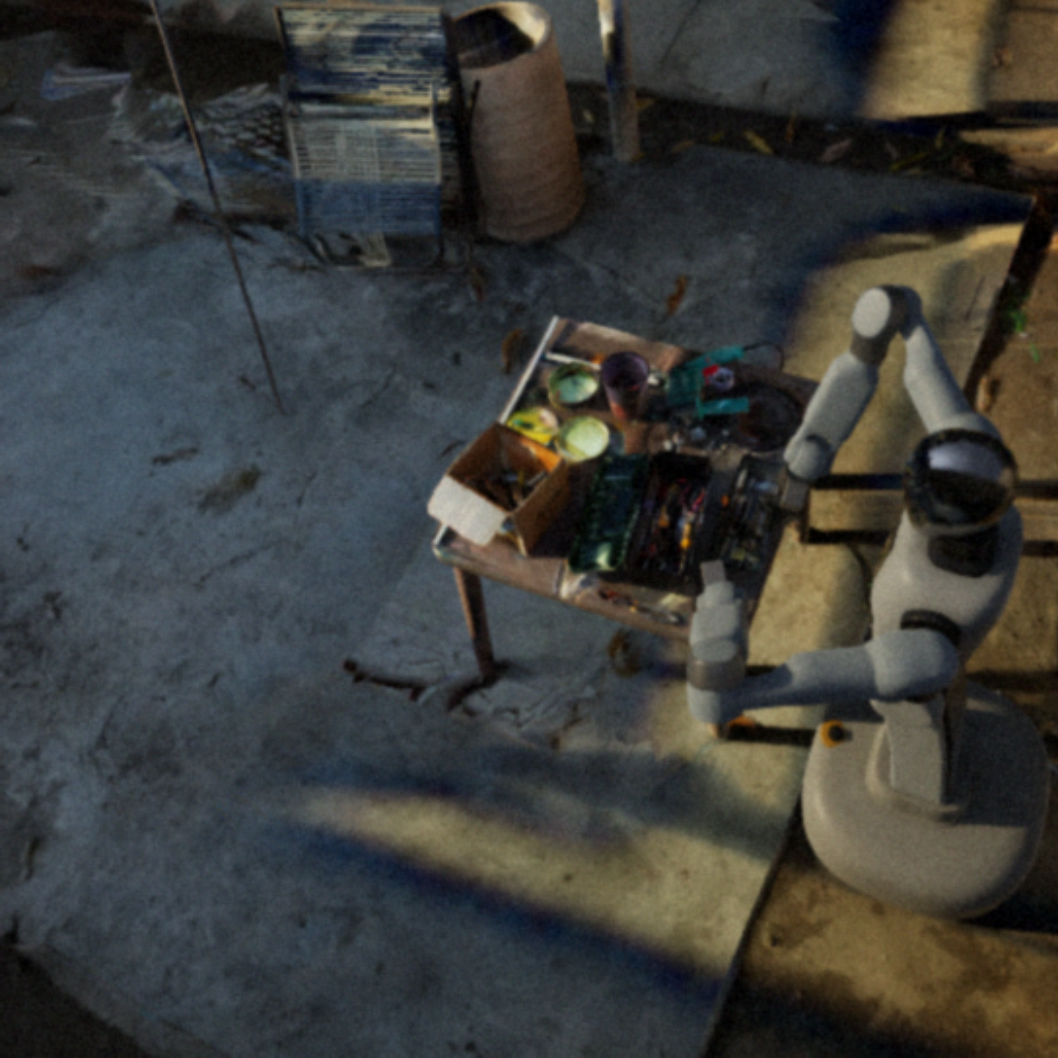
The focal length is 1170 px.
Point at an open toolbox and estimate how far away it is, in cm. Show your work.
Pixel: (679, 479)
Edge pixels: (585, 505), (699, 527)
Size in pixels = sqrt((699 - 585)^2 + (527 - 505)^2) = 116 px
Actual size ≈ 28.1 cm
Depth = focal length * actual size / size in pixels = 1170 * 28.1 / 116 = 283.4 cm
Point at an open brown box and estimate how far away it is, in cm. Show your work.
Pixel: (479, 520)
Edge pixels: (472, 540), (540, 441)
Size in pixels = sqrt((540 - 472)^2 + (540 - 441)^2) = 120 px
Actual size ≈ 28.2 cm
Depth = focal length * actual size / size in pixels = 1170 * 28.2 / 120 = 274.9 cm
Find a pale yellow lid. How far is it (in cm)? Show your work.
Pixel: (594, 438)
Edge pixels: (554, 439), (608, 439)
Size in pixels = 608 - 554 = 54 px
Actual size ≈ 13.4 cm
Depth = focal length * actual size / size in pixels = 1170 * 13.4 / 54 = 290.3 cm
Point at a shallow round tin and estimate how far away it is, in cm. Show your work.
Pixel: (590, 380)
Edge pixels: (546, 386), (600, 386)
Size in pixels = 600 - 546 = 54 px
Actual size ≈ 13.8 cm
Depth = focal length * actual size / size in pixels = 1170 * 13.8 / 54 = 299.0 cm
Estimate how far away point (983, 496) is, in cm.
177.8
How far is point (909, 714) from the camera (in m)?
2.286
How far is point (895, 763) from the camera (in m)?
2.585
